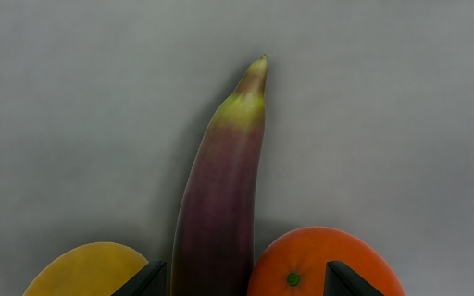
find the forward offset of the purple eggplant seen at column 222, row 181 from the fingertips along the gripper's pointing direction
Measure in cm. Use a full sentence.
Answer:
The fingertips would come level with the purple eggplant seen at column 222, row 181 after a forward move of 5.1cm.
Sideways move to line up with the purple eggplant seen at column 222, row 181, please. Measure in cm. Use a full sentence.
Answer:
Relative to the jaws, the side-to-side position of the purple eggplant seen at column 222, row 181 is 1.0cm left.
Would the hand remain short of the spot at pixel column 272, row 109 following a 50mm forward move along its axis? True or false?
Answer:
True
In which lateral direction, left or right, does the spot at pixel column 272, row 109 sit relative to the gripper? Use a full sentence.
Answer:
Compared with the jaws, the spot at pixel column 272, row 109 is off to the right.
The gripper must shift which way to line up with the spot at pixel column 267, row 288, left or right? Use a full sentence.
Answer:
Measured against the claw, the spot at pixel column 267, row 288 lies right.
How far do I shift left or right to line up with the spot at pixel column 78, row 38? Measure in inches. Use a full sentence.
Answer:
The side-to-side move that centers the gripper on the spot at pixel column 78, row 38 is 3.6in left.
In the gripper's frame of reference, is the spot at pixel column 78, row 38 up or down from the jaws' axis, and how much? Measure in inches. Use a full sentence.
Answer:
The up/down offset of the spot at pixel column 78, row 38 from the tool axis, in gripper coordinates, is 3.5in up.
